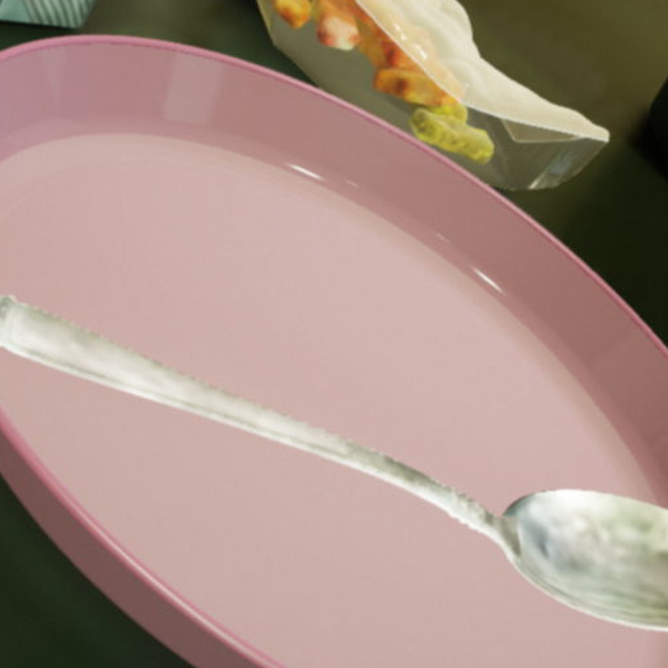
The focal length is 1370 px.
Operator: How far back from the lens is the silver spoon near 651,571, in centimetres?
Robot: approximately 27.4 cm
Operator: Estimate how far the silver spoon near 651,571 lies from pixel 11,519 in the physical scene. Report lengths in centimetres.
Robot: approximately 13.2 cm
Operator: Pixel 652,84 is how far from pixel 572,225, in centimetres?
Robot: approximately 19.4 cm
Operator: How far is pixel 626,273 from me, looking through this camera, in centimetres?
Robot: approximately 41.1 cm
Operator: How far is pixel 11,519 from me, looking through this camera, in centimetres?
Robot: approximately 20.7 cm
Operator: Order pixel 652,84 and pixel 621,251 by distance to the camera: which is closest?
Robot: pixel 621,251
